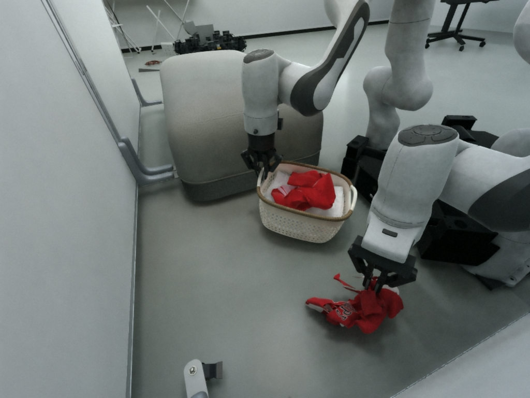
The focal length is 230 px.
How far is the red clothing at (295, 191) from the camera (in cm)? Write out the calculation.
Real size ≈ 19.3 cm
Endpoints: (271, 193), (334, 188)
Apparent size = √((334 − 271)² + (193 − 188)²) = 63 px
Distance from the camera = focal length × real size / apparent size = 230 × 19.3 / 63 = 70.5 cm
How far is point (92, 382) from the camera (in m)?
0.35
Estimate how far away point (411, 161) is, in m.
0.31
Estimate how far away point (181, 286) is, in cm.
65.9
